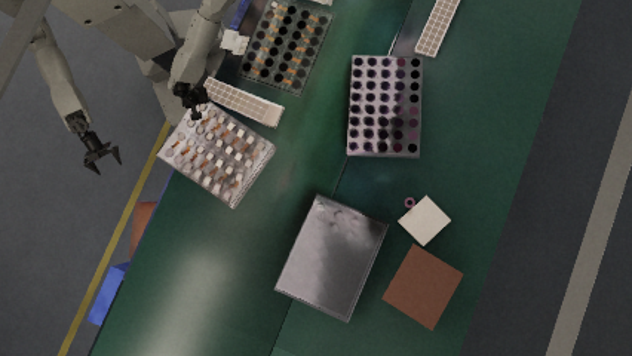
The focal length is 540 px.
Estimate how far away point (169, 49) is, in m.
2.47
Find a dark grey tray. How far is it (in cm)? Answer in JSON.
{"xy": [291, 63], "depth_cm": 244.4}
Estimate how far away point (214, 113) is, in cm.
238.6
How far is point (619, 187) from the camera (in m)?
1.21
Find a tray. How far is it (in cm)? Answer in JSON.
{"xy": [208, 159], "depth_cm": 234.8}
